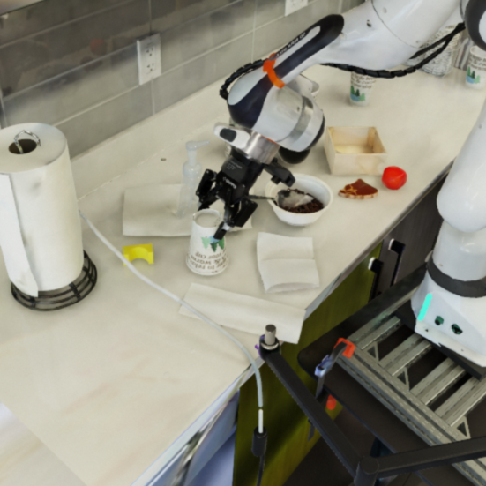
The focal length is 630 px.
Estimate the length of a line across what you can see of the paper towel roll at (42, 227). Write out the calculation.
Actual size ≈ 31.4 cm
Opposite edges: (15, 125), (58, 288)
Size in pixels = √((58 - 15)² + (288 - 125)²) = 169 px
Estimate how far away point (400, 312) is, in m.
1.287
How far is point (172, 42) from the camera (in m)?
1.537
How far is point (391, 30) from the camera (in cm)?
93.9
